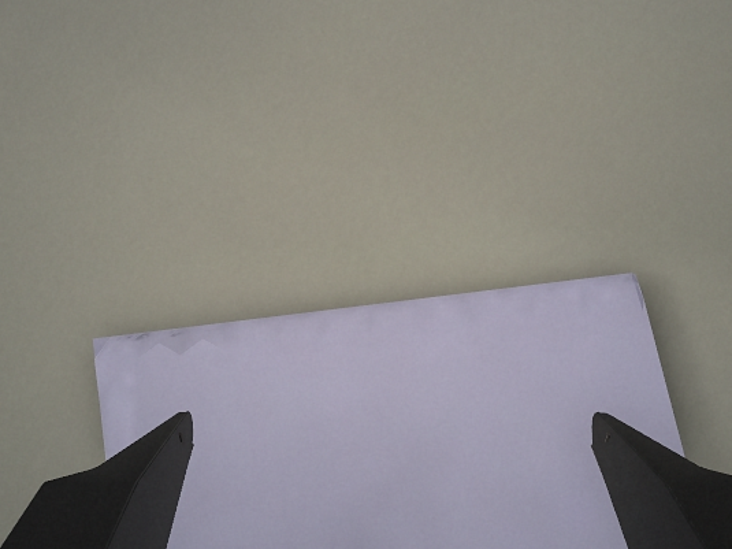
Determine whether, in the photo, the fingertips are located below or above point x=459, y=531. Above
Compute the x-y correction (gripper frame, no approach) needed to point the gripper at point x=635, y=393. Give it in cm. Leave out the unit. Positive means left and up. [-5.8, -1.6]
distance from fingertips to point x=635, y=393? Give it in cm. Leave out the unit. 7.5
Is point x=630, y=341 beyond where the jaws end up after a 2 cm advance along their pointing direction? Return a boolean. True
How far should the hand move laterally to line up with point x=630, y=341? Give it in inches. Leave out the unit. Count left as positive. -2.3
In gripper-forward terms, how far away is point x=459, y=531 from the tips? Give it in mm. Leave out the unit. 40
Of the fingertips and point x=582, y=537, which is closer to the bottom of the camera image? Point x=582, y=537
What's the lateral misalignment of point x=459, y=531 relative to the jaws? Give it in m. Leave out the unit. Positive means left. -0.017
